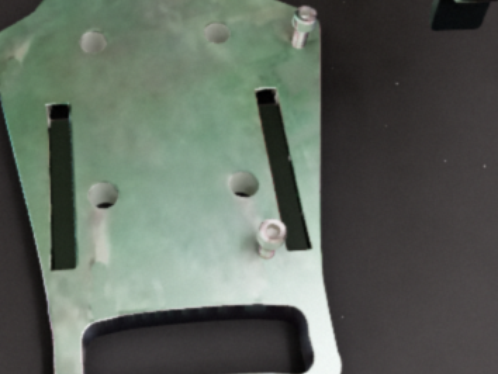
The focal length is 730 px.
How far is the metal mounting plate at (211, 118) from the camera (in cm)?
36.7
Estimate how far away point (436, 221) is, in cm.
38.1
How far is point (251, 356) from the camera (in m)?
0.35
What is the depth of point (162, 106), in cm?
39.1
